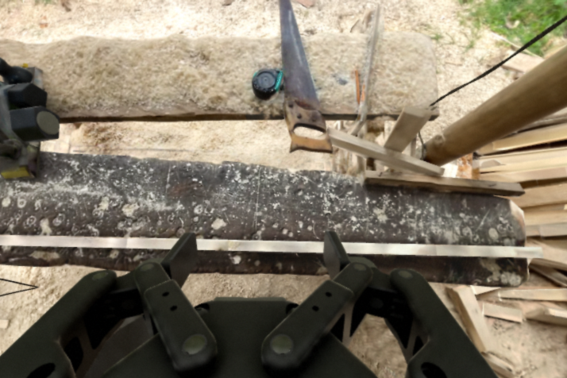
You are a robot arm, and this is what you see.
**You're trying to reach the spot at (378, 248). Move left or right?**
Right.

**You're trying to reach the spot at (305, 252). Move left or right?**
Right.

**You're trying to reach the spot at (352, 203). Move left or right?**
Right.

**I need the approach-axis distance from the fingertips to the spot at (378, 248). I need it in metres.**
0.31 metres.

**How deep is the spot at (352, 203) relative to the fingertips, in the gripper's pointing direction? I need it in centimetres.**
38 centimetres.

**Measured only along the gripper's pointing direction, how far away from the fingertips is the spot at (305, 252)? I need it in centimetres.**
31 centimetres.

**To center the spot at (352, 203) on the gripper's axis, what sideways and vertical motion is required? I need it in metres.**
0.20 metres to the right / 0.11 metres down.

